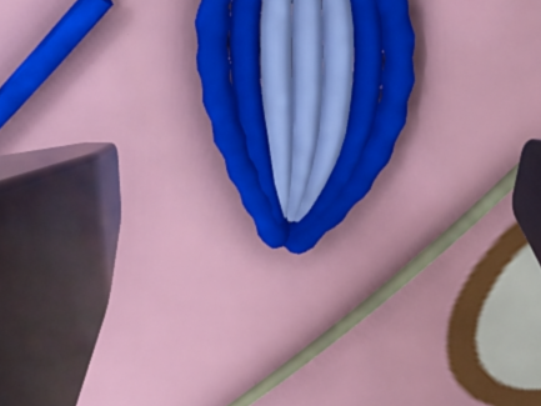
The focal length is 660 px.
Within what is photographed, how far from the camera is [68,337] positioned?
5.6 cm

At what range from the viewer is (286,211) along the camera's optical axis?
0.422ft

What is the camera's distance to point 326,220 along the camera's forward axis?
0.420ft

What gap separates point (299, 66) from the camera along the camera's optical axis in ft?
0.374

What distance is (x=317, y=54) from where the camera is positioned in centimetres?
11.3

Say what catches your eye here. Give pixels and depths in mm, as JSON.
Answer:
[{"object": "thin stick", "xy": [504, 183], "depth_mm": 133}, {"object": "blue petal", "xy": [299, 179], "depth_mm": 125}]

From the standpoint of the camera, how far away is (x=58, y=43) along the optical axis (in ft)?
0.352

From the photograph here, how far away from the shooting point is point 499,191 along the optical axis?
0.134 m

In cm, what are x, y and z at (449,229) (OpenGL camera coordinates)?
(3.8, -0.6, -13.8)

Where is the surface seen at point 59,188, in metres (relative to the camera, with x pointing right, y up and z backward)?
(-0.017, 0.001, -0.051)

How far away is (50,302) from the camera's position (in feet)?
0.167
